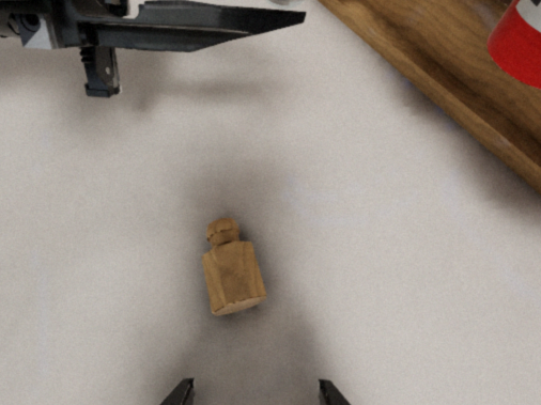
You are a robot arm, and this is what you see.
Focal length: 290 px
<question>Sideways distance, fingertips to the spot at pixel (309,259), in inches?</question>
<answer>right by 0.9</answer>
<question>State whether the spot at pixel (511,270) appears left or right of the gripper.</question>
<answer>right</answer>
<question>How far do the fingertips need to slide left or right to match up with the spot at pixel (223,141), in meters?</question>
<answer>left by 0.021</answer>
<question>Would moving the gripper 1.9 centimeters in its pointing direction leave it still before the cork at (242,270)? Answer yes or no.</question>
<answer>Yes</answer>
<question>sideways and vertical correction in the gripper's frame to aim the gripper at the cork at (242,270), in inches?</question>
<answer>left by 0.2; up by 0.6</answer>
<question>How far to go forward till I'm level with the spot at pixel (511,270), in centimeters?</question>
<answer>4.8</answer>
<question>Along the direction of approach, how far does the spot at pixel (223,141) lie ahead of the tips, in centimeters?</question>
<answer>10.3</answer>
